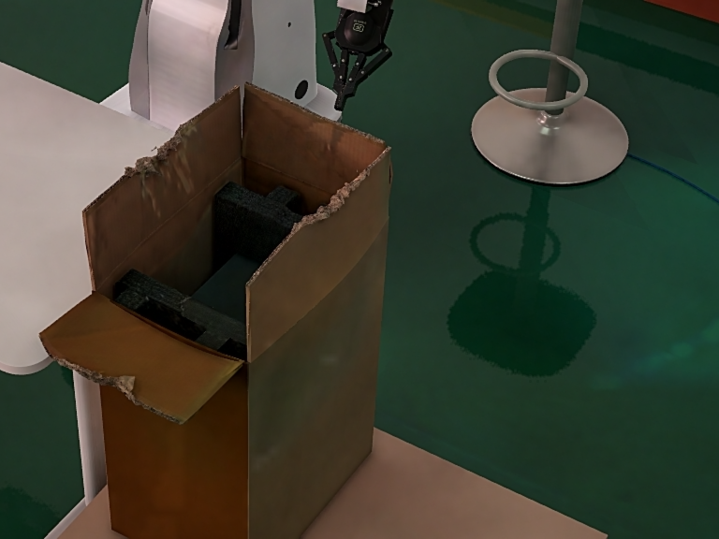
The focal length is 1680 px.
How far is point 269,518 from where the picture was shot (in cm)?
272.6

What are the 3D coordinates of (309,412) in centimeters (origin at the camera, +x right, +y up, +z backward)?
(-8.0, -22.9, -269.0)

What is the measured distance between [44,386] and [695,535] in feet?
4.330

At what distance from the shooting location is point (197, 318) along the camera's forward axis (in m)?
2.506

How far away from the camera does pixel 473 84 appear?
13.939 ft

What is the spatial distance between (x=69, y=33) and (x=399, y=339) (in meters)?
1.377

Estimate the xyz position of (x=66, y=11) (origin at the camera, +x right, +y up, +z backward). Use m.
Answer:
(-0.771, 0.677, -4.411)

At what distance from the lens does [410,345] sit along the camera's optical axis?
353.1 cm

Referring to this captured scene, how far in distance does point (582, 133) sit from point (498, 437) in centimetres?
100.1

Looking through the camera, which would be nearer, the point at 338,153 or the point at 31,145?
the point at 338,153

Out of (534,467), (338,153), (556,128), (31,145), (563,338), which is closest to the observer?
(338,153)

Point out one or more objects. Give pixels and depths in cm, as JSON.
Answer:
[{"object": "large open cardboard box", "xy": [315, 397], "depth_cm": 268.8}]

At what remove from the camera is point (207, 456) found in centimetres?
260.3

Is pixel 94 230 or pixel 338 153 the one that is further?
pixel 338 153

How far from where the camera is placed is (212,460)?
8.544 ft

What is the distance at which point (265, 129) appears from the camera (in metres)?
2.704

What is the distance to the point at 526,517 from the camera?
294.6cm

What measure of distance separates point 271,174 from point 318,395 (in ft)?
1.216
